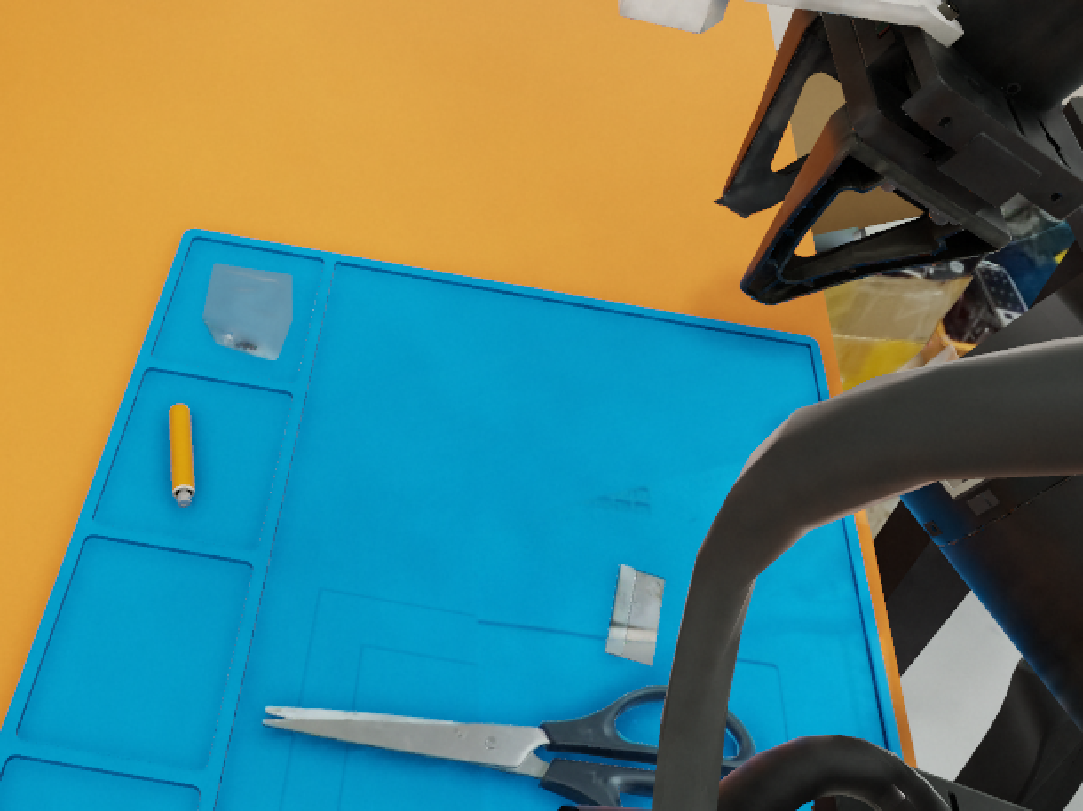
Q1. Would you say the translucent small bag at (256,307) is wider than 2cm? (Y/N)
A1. Y

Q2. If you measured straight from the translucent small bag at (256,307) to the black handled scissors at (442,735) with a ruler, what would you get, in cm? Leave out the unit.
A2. 20.9

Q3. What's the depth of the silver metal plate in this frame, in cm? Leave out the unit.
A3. 45.6

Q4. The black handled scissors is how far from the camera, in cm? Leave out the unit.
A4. 40.2

